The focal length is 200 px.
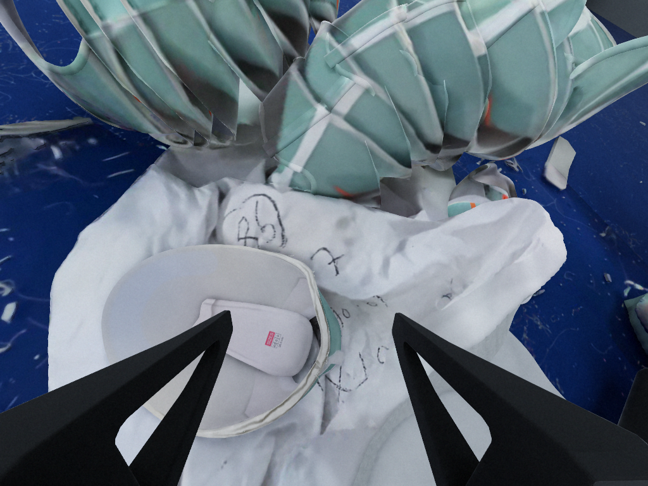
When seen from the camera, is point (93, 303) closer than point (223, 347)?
No

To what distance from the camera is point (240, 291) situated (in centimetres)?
29.0

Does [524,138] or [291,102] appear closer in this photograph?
[291,102]

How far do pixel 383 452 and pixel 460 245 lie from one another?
0.316m

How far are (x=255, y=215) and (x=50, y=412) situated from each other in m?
0.241

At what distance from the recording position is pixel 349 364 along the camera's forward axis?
11.32 inches

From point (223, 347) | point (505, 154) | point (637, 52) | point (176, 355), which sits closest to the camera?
point (176, 355)

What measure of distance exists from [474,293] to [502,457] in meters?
0.260

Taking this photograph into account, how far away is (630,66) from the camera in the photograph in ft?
0.715

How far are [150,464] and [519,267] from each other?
15.41 inches

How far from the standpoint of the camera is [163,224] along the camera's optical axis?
0.306m

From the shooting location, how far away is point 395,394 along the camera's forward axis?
273 millimetres

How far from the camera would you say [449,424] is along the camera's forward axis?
0.262ft

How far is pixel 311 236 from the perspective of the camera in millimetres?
263

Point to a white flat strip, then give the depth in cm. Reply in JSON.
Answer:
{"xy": [563, 155], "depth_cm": 68.0}

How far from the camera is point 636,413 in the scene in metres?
0.311

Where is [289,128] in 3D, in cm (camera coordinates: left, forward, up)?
(4.0, 23.5, 13.3)

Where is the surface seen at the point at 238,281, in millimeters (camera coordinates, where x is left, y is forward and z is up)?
(121, 287, -54)
